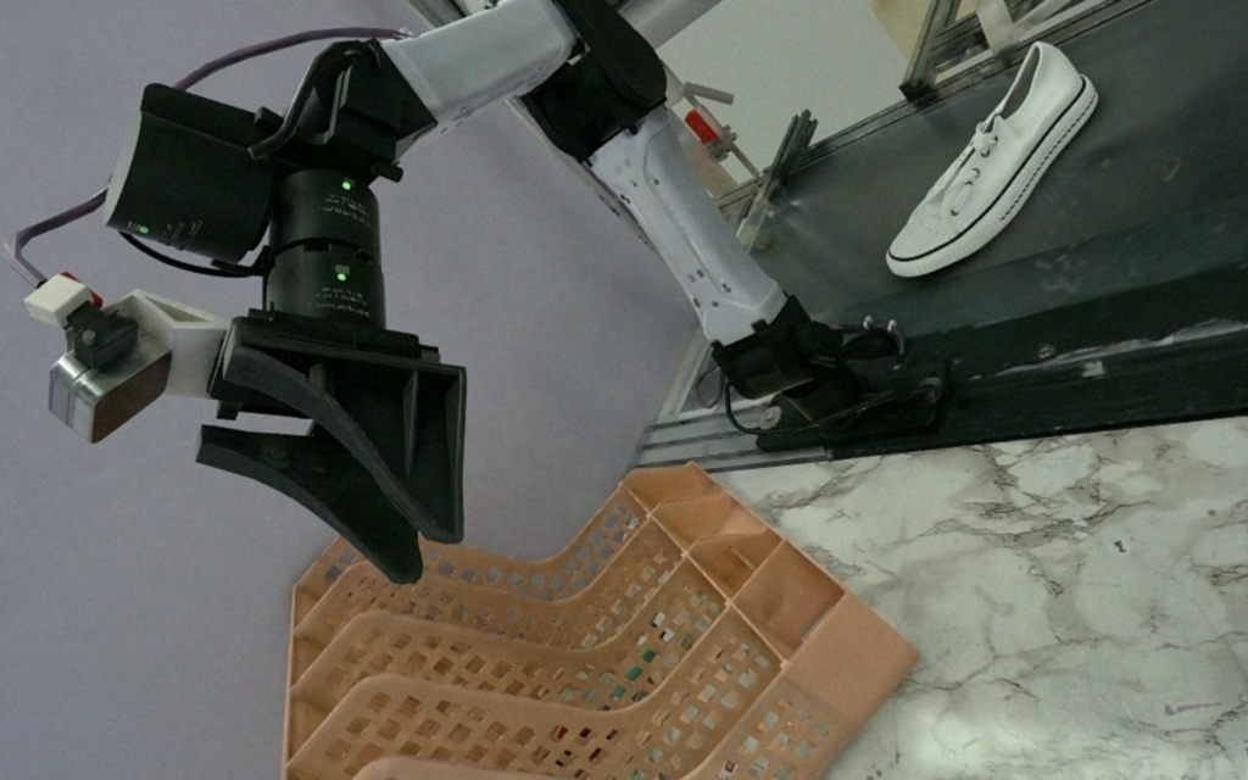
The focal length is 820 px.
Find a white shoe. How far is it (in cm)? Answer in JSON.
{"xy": [1056, 88], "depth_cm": 78.5}
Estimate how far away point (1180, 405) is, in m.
0.545
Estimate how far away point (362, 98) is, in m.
0.430
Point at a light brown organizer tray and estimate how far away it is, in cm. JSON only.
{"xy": [377, 698], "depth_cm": 67.5}
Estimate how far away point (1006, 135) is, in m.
0.788
